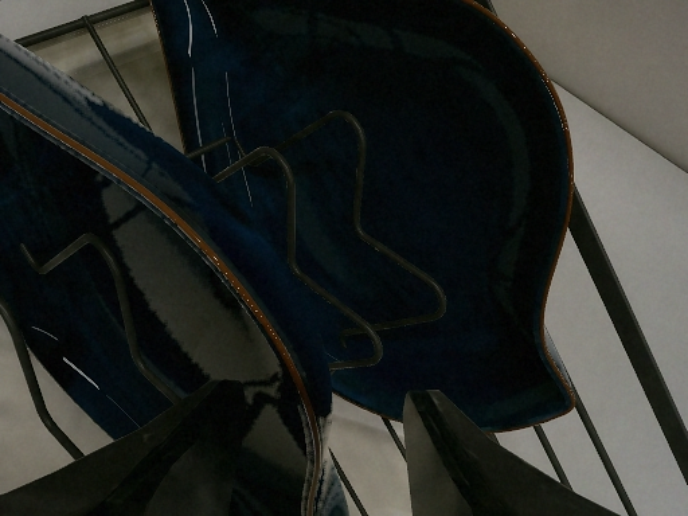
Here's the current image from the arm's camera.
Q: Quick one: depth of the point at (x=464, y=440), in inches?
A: Around 4 in
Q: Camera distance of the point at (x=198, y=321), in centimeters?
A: Around 19 cm
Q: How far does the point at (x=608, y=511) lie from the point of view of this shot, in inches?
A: Around 3 in
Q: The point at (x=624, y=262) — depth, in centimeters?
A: Around 43 cm
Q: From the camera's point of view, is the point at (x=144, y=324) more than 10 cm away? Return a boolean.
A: True
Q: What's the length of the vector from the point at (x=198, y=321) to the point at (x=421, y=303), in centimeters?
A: Around 9 cm
